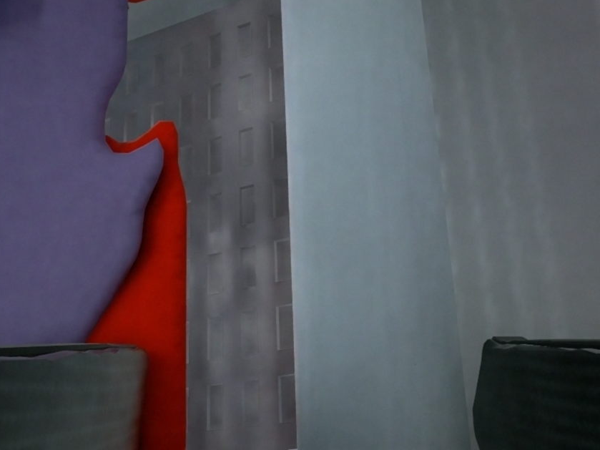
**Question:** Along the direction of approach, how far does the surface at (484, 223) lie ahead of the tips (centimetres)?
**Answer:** 7.1

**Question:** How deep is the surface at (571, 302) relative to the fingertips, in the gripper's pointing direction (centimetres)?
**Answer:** 5.1

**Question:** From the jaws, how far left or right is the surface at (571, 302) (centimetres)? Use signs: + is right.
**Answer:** 5.5

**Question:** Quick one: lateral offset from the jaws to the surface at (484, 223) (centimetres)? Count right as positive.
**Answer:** 4.3

